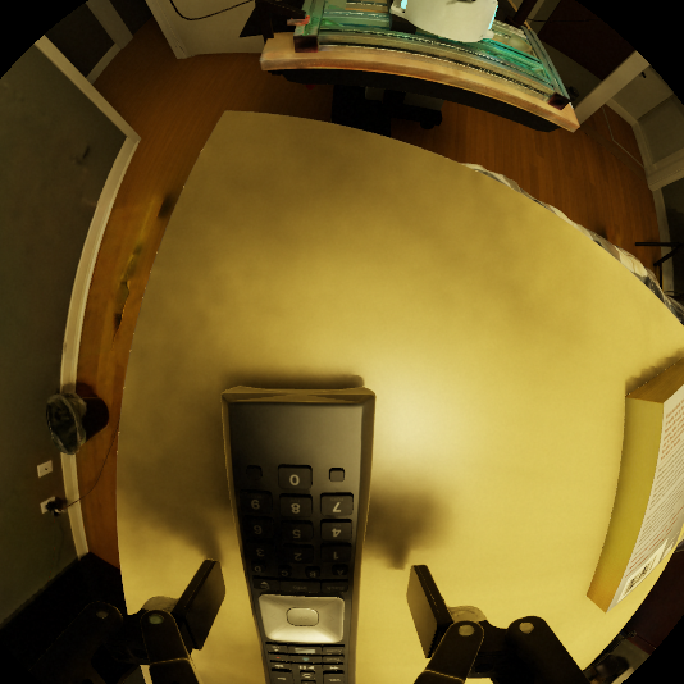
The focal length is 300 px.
nearer the camera, the waste bin at (69,423) or the book at (655,409) = book
the remote at (306,629) depth estimate (metres) = 0.082
Euclidean distance the waste bin at (69,423) to the book at (655,409) (metres) = 1.715
the spot at (454,295) ↔ the remote at (306,629) distance (metres) = 0.152
deeper of the spot at (99,150) and the spot at (454,295) = spot at (99,150)
the spot at (507,609) camera distance (metres) = 0.113
the spot at (48,332) camera depth (metres) = 0.917
